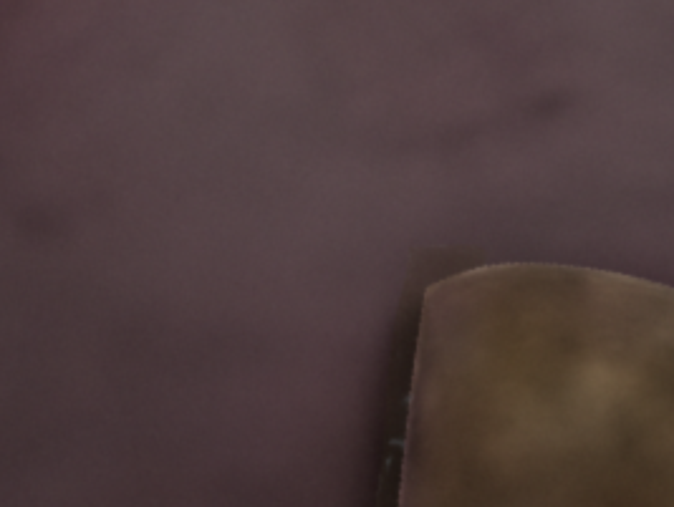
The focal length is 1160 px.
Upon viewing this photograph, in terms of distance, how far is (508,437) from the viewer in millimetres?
136

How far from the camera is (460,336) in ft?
0.496

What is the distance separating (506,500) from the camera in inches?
5.13

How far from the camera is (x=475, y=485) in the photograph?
5.26 inches

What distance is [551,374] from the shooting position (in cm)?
14.1

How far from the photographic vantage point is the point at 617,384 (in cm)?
13.8

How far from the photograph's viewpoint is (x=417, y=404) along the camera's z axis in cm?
14.8

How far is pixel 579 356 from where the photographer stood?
0.468 ft
